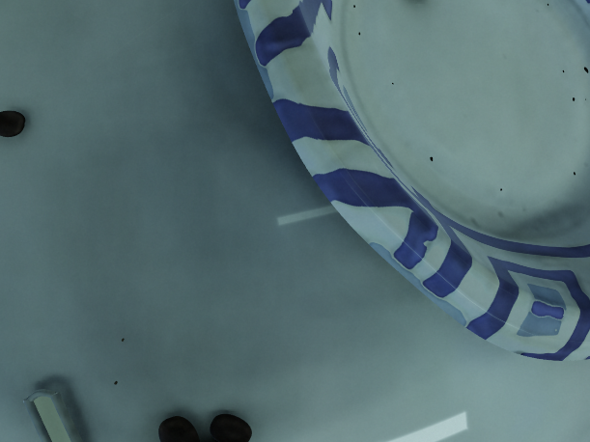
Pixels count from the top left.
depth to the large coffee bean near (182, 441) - 8.2 cm
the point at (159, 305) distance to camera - 8.9 cm
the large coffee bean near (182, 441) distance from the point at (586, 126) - 14.4 cm
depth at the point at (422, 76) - 10.2 cm
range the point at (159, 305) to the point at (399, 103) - 7.5 cm
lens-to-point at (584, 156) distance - 10.9 cm
